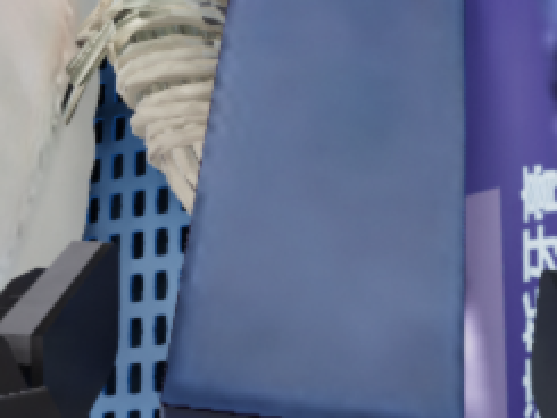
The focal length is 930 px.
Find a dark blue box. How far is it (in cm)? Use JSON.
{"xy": [308, 151], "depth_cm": 17.8}
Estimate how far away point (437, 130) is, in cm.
18.4
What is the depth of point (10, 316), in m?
0.121
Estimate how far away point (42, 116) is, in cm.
24.5
